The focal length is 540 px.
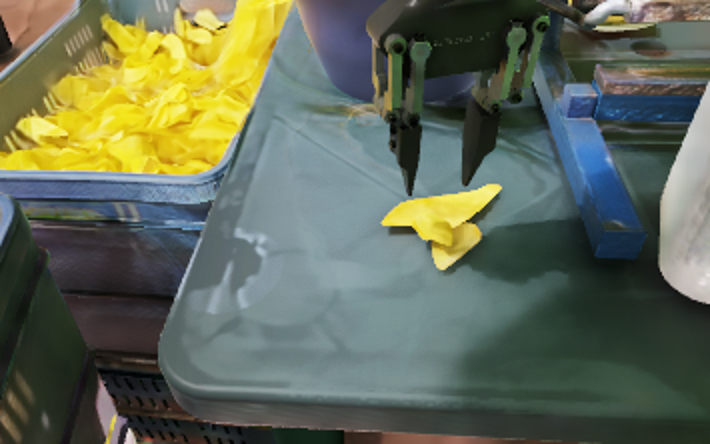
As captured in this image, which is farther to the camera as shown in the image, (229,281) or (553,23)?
(553,23)

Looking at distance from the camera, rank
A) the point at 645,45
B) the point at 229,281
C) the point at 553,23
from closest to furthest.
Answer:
the point at 229,281 → the point at 553,23 → the point at 645,45

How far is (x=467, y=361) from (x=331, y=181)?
0.189m

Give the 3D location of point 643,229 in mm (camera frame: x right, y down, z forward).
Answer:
(176, 3, 352)

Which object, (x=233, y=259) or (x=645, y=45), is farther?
(x=645, y=45)

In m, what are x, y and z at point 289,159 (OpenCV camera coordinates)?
(-0.061, -0.056, 0.471)

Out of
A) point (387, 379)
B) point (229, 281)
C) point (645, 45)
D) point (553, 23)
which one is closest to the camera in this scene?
point (387, 379)

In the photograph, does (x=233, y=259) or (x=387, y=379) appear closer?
(x=387, y=379)

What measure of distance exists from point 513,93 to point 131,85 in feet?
2.540

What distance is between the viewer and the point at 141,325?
0.675 m

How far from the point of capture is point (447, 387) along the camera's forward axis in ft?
1.012

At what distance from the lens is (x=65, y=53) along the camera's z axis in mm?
847

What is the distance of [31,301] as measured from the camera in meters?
0.409

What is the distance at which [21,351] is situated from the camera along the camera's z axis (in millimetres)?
404

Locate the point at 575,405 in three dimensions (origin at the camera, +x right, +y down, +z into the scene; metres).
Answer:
(0.114, 0.096, 0.300)

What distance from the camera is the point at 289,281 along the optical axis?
368 millimetres

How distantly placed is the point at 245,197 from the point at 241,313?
118mm

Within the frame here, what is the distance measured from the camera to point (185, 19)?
972 mm

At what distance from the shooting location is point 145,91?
871 mm

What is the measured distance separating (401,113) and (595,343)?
0.173 meters

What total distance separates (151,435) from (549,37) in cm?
86.7

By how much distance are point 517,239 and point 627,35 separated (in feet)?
1.188

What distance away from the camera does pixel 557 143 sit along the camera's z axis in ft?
1.513
